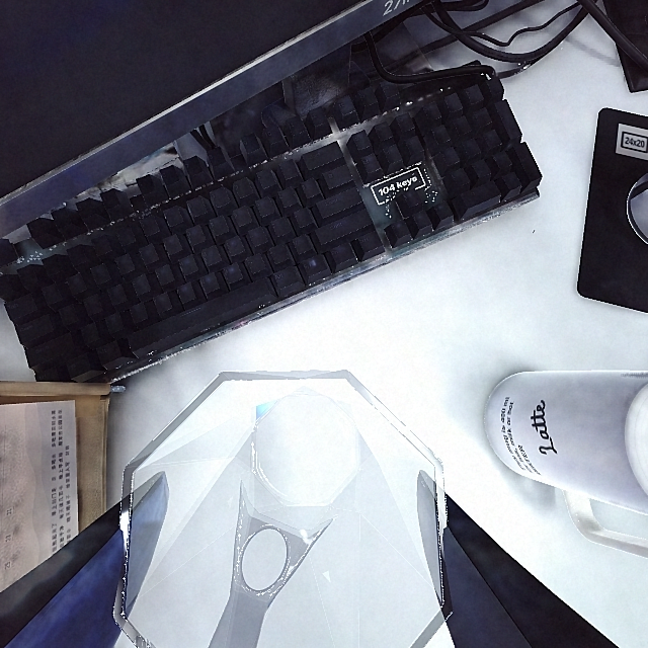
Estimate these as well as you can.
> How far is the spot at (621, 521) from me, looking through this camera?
roughly 0.253 m
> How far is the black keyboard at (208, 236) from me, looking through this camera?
roughly 0.256 m
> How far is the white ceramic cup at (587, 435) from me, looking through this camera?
roughly 0.169 m
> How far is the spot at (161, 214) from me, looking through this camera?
roughly 0.265 m
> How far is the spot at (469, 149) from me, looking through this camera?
roughly 0.265 m
